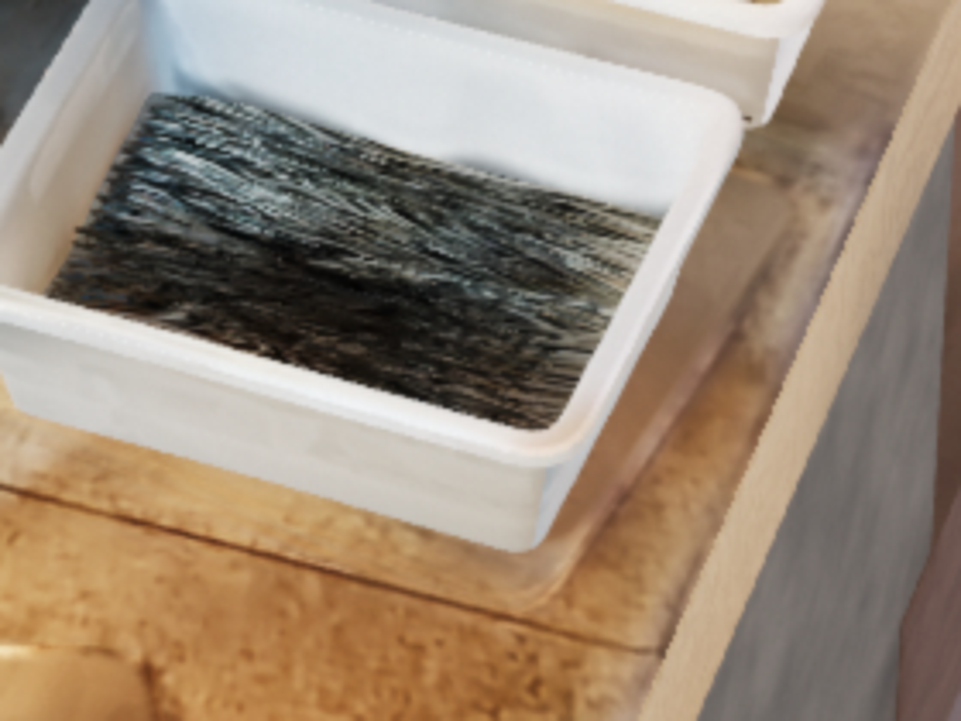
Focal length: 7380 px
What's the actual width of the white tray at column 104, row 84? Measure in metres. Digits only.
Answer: 0.4
